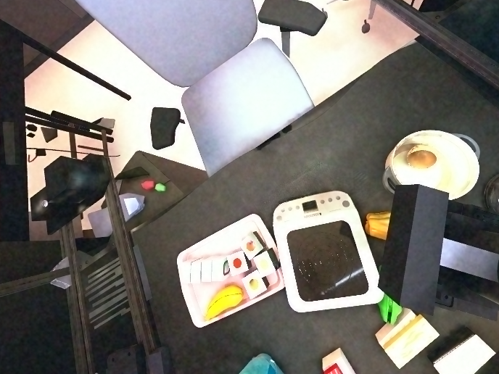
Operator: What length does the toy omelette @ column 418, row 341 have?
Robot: roughly 7.5 centimeters
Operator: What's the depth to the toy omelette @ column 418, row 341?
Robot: roughly 24.8 centimeters
